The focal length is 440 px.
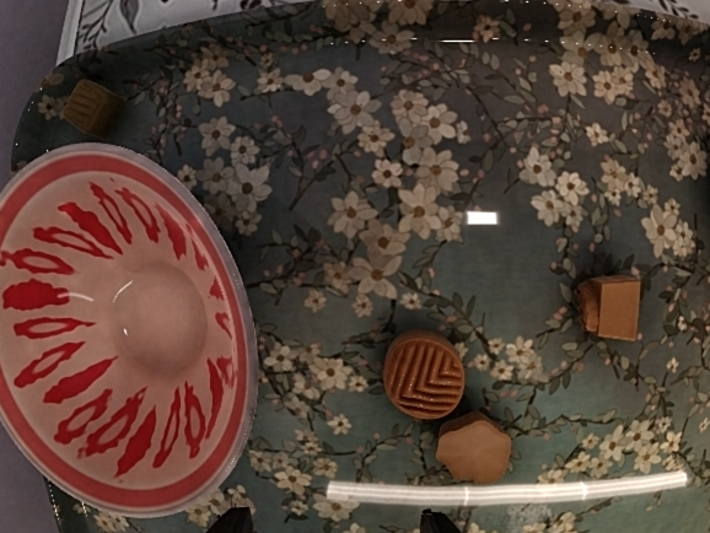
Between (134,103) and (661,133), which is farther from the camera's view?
(134,103)

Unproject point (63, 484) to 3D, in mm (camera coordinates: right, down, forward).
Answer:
(-103, 80, 119)

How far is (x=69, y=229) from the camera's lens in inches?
5.46

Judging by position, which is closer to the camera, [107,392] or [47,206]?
[47,206]

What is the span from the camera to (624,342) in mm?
148

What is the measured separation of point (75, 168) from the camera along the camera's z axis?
0.115 m

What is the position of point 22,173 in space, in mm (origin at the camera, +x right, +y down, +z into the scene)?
(-108, -30, 112)

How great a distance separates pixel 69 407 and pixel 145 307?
0.175ft

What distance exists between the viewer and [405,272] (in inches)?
6.19

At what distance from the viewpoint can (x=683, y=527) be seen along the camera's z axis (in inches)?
5.86

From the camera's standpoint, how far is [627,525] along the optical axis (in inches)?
5.99

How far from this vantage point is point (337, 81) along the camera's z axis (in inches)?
6.21

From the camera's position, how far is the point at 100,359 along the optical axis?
0.158 m

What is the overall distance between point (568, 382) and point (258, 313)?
0.123 m

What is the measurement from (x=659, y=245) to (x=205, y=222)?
0.533 feet

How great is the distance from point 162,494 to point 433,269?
0.120 metres
